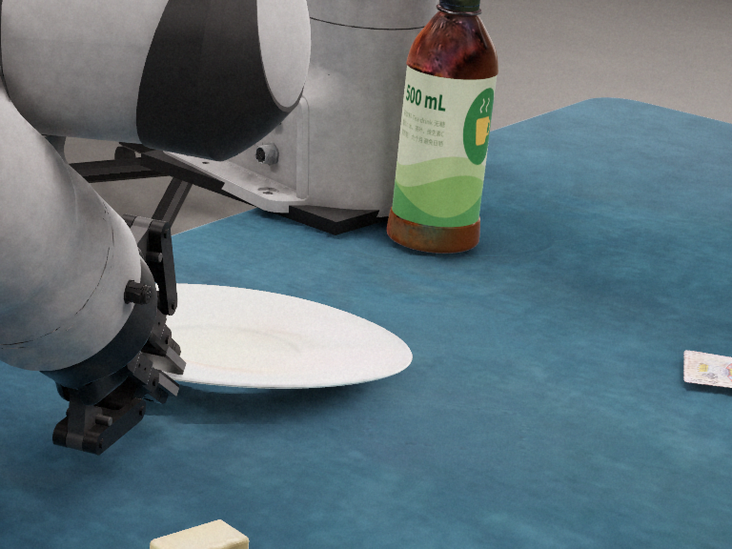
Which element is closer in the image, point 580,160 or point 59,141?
point 59,141

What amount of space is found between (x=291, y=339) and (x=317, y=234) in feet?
0.76

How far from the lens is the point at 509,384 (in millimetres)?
1164

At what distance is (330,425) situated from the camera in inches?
42.59

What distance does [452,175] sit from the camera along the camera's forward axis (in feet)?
4.45

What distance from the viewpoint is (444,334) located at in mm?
1234

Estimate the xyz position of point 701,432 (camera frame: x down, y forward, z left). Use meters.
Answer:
(0.093, 1.124, -0.198)

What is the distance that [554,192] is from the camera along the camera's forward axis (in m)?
1.56

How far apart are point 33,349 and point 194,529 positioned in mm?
130

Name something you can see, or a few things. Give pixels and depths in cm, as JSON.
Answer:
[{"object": "brown drink bottle", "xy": [460, 83], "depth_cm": 133.3}, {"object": "white plate", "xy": [249, 354], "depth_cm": 114.8}]

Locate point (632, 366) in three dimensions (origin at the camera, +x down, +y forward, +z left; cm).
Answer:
(5.8, 121.2, -16.9)

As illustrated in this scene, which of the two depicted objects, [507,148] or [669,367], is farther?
[507,148]

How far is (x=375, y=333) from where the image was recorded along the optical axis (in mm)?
1188

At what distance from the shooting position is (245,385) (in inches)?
41.24

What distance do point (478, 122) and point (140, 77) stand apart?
60.9 centimetres

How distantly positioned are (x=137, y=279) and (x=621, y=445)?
0.35 metres

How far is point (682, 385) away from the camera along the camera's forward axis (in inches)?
46.86

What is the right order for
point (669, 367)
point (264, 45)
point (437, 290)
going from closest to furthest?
point (264, 45)
point (669, 367)
point (437, 290)
